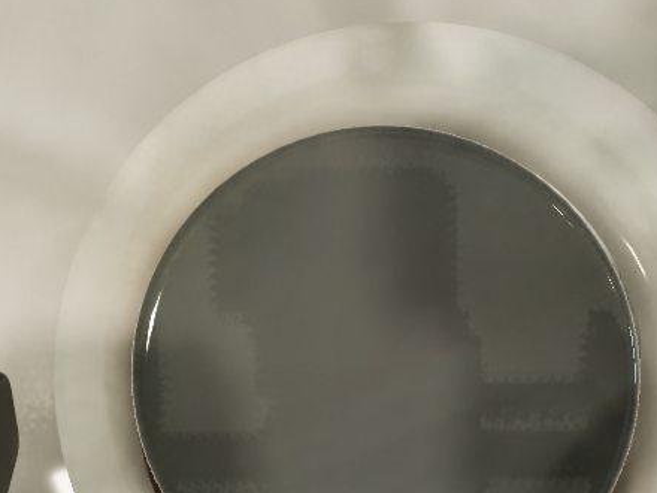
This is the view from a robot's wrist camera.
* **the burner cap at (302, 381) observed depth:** 12.4 centimeters
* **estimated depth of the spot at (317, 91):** 14.1 centimeters
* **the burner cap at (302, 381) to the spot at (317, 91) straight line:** 4.4 centimeters
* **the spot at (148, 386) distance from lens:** 12.5 centimeters
